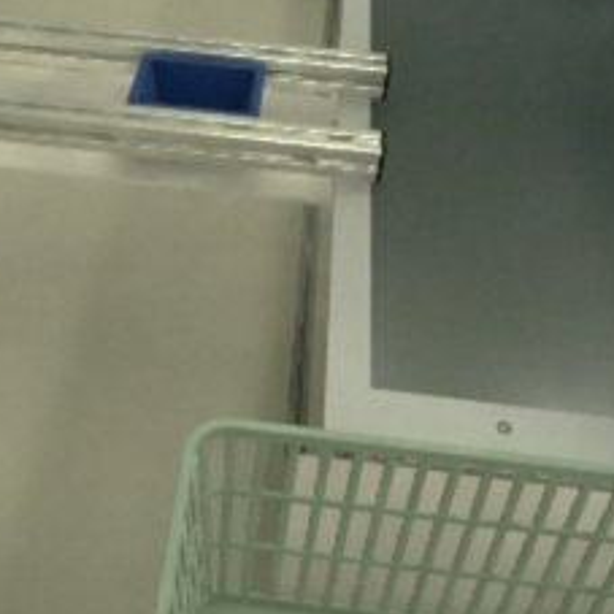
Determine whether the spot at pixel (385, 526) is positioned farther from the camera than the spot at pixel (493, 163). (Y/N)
N

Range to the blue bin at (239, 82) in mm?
824

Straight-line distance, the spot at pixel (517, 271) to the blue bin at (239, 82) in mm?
294

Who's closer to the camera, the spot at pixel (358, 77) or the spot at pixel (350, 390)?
spot at pixel (350, 390)

